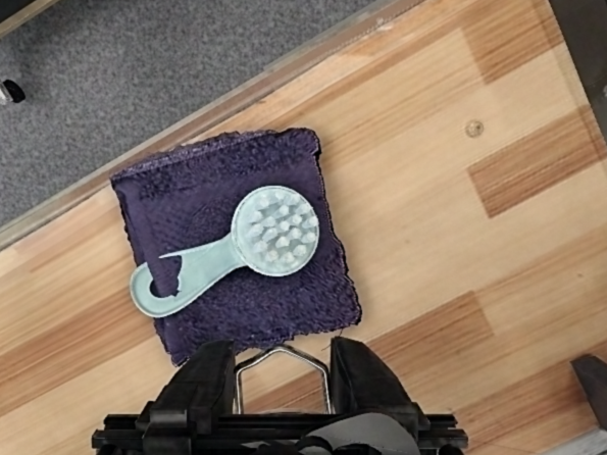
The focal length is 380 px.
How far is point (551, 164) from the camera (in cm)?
19.4
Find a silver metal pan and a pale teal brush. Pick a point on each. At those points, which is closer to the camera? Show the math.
Silver metal pan: at (249, 363), depth: about 14.1 cm
Pale teal brush: at (280, 241), depth: about 16.5 cm
Compare the depths: 14.1 < 16.5
Closer to the camera: silver metal pan
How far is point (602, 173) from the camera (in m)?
0.195
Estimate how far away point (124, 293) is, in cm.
20.7
